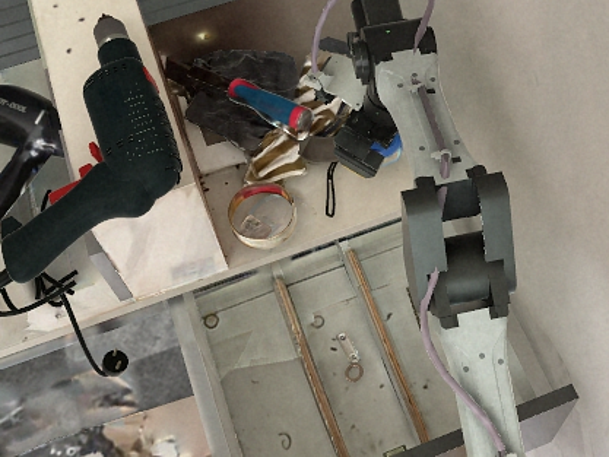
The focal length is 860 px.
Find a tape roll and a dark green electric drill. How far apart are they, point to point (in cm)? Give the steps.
Tape roll: pixel (279, 190), depth ≈ 111.2 cm
Dark green electric drill: pixel (133, 101), depth ≈ 86.9 cm
Gap across the image ≈ 15.3 cm
Depth gap = 111.2 − 86.9 = 24.3 cm
Total distance = √(gap across the image² + depth gap²) = √(15.3² + 24.3²) = 28.7 cm
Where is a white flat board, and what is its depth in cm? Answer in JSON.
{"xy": [206, 162], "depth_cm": 113.6}
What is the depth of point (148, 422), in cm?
173.4
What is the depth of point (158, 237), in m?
0.946
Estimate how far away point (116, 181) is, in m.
0.837
